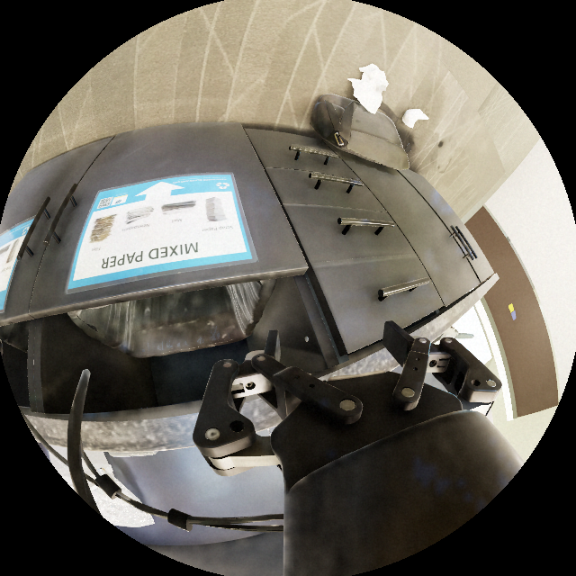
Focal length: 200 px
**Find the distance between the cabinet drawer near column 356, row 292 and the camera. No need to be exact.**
0.30 meters or so.

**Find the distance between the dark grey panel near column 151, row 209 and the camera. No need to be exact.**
0.26 meters or so.

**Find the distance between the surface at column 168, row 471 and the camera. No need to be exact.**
0.45 meters or so.

